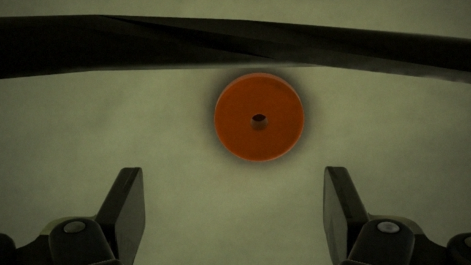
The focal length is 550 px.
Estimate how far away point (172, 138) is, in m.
0.240
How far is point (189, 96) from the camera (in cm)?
23.2
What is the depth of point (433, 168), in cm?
24.3
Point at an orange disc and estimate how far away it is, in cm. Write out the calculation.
Location: (263, 135)
Endpoints: (214, 117), (304, 117)
Span in pixels = 304 − 214 = 90 px
True span ≈ 3.7 cm
Distance = focal length × true span / span in pixels = 550 × 3.7 / 90 = 22.6 cm
